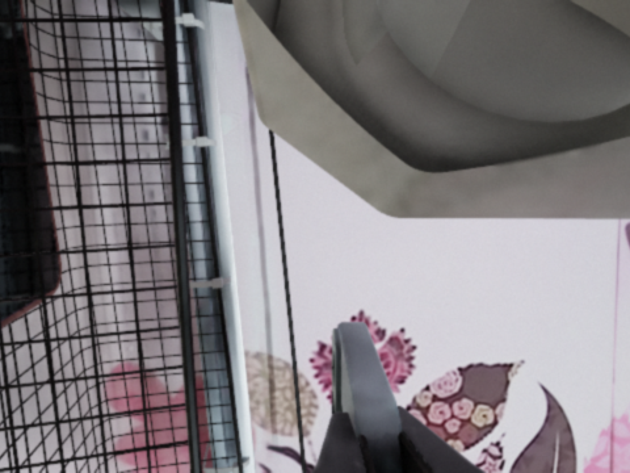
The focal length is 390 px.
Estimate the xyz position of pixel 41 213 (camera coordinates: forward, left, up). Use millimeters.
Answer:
(176, 125, 10)

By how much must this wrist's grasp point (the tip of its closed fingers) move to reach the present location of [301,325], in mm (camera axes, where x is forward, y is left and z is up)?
(211, 25, -19)

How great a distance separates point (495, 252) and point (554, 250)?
0.05 metres

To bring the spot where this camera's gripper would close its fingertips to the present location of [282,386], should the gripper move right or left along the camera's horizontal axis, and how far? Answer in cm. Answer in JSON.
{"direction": "left", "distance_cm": 4.0}

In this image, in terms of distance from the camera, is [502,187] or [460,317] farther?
[460,317]

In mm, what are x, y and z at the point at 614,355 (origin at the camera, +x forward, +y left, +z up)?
(343, -264, -105)

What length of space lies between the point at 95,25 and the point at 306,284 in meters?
0.24

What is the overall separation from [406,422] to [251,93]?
0.25m

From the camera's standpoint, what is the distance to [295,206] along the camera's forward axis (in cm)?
30.0

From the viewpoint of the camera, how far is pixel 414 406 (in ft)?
1.09

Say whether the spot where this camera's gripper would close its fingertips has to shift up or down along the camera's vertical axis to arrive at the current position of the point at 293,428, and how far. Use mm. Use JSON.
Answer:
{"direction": "down", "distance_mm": 109}

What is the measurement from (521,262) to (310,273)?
17.7 cm

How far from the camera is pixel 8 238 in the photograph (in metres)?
0.15

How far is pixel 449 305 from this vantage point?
12.70 inches

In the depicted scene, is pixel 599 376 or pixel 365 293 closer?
pixel 365 293

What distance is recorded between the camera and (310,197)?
300mm

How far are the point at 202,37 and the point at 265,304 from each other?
0.19 m

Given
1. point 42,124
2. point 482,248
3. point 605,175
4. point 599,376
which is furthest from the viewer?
point 599,376

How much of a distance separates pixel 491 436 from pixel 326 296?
0.642 ft

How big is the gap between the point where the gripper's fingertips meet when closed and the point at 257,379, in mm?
231

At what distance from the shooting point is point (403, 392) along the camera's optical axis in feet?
1.08

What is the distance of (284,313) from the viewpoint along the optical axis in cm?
31.1

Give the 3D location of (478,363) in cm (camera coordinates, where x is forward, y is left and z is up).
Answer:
(33.2, -13.9, -10.8)

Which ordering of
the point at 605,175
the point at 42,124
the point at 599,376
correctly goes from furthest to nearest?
the point at 599,376 → the point at 42,124 → the point at 605,175

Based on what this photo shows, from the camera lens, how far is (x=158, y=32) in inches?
9.76

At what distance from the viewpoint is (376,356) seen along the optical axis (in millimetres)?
112
